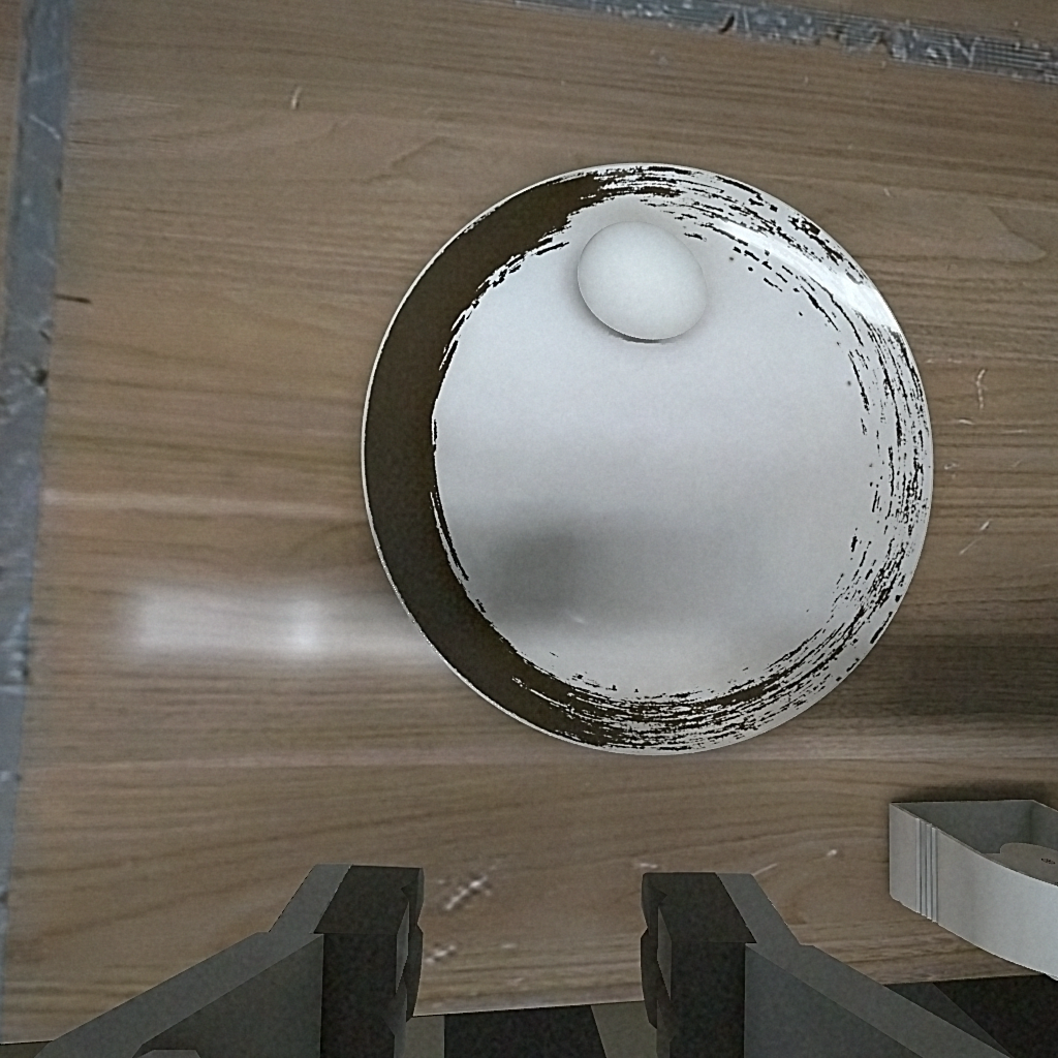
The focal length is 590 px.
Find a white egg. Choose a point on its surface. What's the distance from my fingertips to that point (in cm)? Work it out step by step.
Where the fingertips would meet: at (532, 913), depth ≈ 8.5 cm
White egg: at (626, 271), depth ≈ 23.1 cm
Ahead = object depth - fingertip depth = 23.1 - 8.5 = 14.6 cm
Right of the fingertips ≈ 3.8 cm
Down from the fingertips ≈ -15.6 cm
Straight-line distance = √(ahead² + right² + down²) = √(14.6² + 3.8² + (-15.6)²) = 21.7 cm
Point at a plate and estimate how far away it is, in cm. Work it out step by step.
Position in the image: (693, 583)
Opposite edges: (646, 163), (646, 755)
Size in pixels = 755 - 163 = 592 px
Actual size ≈ 26.2 cm
Depth = focal length · actual size / size in pixels = 590 · 26.2 / 592 = 26.1 cm
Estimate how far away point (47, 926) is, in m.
0.238
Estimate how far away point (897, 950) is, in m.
0.287
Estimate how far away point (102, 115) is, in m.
0.248
